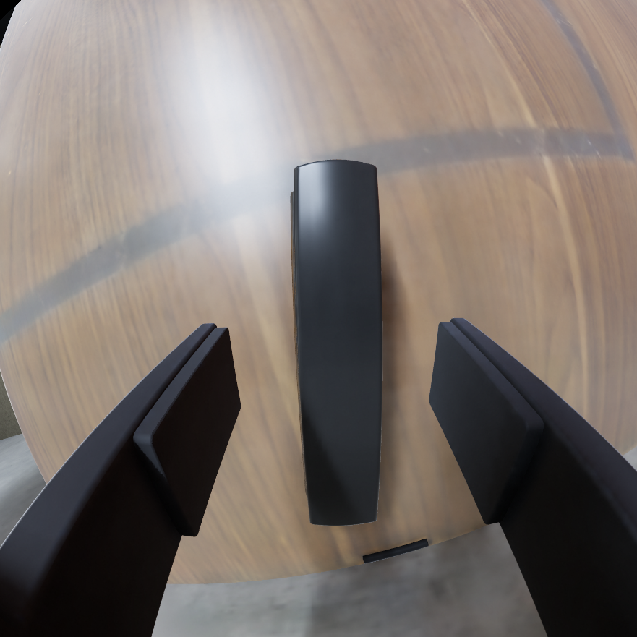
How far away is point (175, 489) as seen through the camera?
40 millimetres

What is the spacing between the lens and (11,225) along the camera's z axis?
0.154m

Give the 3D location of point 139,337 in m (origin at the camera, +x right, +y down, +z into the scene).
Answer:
(-0.095, 0.008, 0.157)

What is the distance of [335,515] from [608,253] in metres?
0.217

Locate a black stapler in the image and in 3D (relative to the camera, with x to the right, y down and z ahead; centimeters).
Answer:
(342,408), at (0.8, 2.9, 10.4)

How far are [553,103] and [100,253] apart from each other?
0.284 metres

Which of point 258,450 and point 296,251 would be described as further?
point 258,450

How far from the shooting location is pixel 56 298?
0.516ft

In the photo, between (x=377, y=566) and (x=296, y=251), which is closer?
(x=296, y=251)

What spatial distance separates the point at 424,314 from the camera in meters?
0.153

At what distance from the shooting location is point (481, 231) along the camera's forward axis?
0.148 meters

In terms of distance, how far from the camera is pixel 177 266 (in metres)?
0.154

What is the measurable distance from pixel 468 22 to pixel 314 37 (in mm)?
102

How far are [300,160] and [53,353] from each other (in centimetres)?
18.4

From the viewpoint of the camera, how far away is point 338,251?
0.095 m

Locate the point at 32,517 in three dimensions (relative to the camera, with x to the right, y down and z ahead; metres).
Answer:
(-0.031, 0.019, 0.020)

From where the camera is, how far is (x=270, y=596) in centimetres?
15.4
